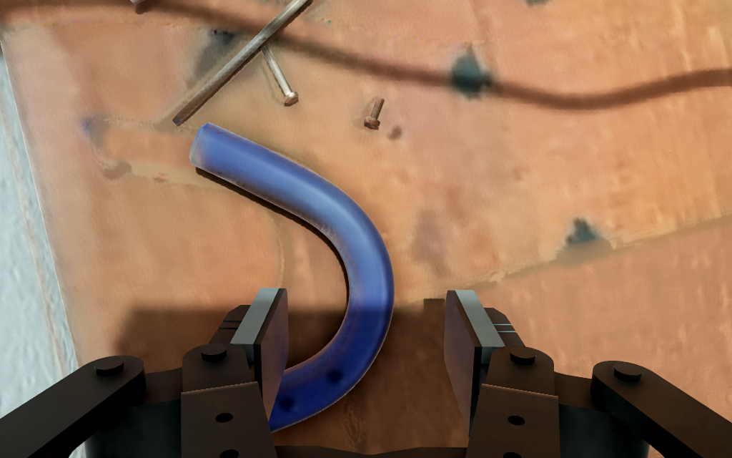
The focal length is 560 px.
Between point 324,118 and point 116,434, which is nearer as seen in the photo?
point 116,434

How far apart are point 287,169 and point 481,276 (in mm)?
72

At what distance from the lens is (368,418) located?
0.186 meters

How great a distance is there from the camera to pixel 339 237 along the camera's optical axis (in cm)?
16.8

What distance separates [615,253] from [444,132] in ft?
0.224

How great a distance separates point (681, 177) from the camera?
183 mm

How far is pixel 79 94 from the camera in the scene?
17.9 centimetres

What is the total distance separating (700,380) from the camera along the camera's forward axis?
0.610 ft

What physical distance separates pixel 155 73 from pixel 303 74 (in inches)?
1.86

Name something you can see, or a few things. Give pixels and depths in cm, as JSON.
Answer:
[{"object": "small screw", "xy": [268, 54], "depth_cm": 17.6}]

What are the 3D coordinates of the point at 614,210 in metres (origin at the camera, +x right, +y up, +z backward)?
(0.081, 0.006, -0.183)

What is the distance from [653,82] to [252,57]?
0.422 ft

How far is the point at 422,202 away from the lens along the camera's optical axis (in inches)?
7.17

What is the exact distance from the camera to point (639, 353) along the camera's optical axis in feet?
0.608

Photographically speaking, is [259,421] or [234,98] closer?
[259,421]

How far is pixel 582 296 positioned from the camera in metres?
0.184

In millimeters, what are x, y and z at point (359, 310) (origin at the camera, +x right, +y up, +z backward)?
(-2, -24, -168)

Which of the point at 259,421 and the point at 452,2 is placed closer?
the point at 259,421
